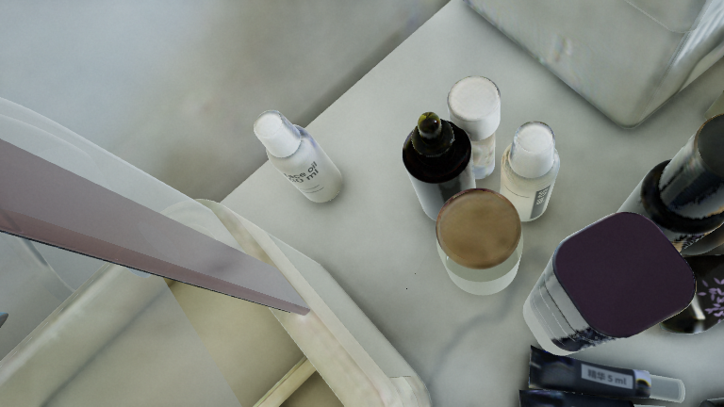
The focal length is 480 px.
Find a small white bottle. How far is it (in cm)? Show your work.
Location: (324, 179)
Opposite edges: (290, 182), (324, 151)
Size in the image = √((324 − 290)² + (182 − 151)²) = 46 px
True size ≈ 3.4 cm
Distance = focal length × true size ÷ size in the image = 480 × 3.4 ÷ 46 = 35.5 cm
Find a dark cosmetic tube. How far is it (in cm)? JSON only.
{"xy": [607, 383], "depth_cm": 29.2}
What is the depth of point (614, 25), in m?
0.286
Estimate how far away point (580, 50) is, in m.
0.330
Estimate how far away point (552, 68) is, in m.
0.375
